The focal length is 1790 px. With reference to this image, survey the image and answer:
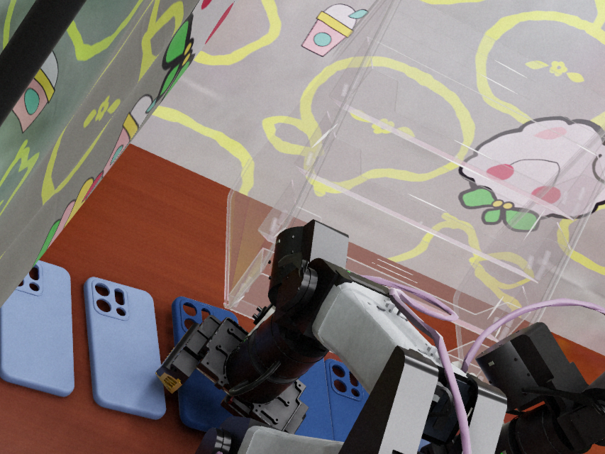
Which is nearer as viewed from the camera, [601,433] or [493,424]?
[493,424]

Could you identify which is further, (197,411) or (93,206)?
(93,206)

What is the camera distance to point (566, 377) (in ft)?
5.43

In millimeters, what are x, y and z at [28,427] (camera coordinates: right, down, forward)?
(-240, 175, 1565)

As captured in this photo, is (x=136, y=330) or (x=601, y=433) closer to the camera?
(x=601, y=433)

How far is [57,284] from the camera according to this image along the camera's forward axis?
1683 millimetres

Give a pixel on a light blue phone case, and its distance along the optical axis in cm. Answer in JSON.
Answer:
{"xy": [114, 347], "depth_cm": 167.1}

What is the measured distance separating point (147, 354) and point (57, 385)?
11.8cm

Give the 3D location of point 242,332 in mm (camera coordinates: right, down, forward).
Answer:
(-54, 96, 1625)

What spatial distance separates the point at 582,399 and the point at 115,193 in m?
0.53

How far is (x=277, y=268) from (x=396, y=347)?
308 mm

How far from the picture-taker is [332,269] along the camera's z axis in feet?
4.76

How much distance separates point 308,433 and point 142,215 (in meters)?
0.29

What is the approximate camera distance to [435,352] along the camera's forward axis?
4.299 feet

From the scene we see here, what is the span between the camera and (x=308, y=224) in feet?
5.15

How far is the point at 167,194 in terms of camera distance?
1.88m

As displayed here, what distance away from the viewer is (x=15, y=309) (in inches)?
64.22

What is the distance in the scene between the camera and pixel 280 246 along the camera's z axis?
1578 mm
